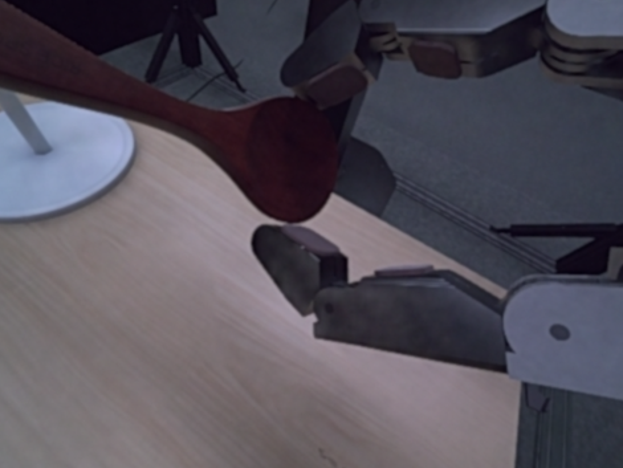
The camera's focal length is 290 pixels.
[request] Depth of the brown wooden utensil near (283,138) from the viewer?
[reply] 16.9 cm.
[request] Report the depth difference of point (66,210) with respect to point (305,159).
[reply] 13.7 cm.
[request] Which is farther away in this picture, point (283,101) or point (387,456)?
[reply] Point (387,456).
[request] Tell which is farther away: point (587,40) or point (13,27).
[reply] Point (587,40).
